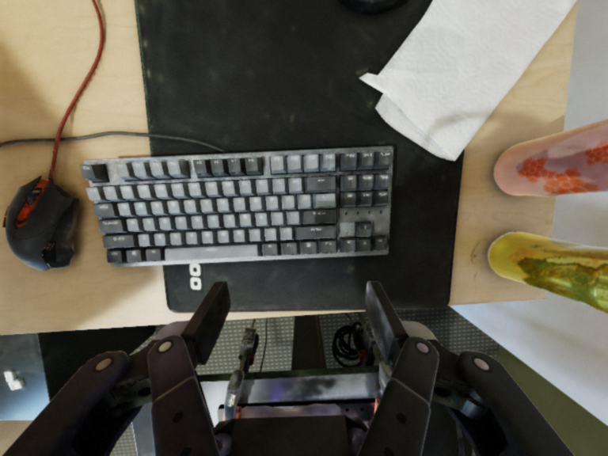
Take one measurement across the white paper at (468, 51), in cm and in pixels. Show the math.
Actual span ~ 13.4 cm
Edges: (423, 16), (512, 85)
Apparent span = sqrt((512 - 423)**2 + (85 - 16)**2) = 113 px
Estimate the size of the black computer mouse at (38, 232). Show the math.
Actual span ~ 11.4 cm
Edges: (35, 269), (44, 179)
Apparent span = sqrt((44 - 35)**2 + (269 - 179)**2) = 90 px
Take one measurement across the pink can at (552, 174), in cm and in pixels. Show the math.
Actual span ~ 6.5 cm
Edges: (549, 135), (555, 197)
Apparent span = sqrt((555 - 549)**2 + (197 - 135)**2) = 62 px
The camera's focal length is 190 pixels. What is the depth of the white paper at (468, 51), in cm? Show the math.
Depth = focal length * actual span / apparent span = 190 * 13.4 / 113 = 22.5 cm
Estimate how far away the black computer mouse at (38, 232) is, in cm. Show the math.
Depth = focal length * actual span / apparent span = 190 * 11.4 / 90 = 24.1 cm
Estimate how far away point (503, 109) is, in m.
0.246
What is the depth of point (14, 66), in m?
0.233
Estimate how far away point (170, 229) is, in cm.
22.8
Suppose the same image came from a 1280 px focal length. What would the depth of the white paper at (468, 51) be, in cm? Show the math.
Depth = focal length * actual span / apparent span = 1280 * 13.4 / 113 = 151.8 cm
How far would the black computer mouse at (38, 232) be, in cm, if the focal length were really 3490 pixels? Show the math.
Depth = focal length * actual span / apparent span = 3490 * 11.4 / 90 = 442.1 cm
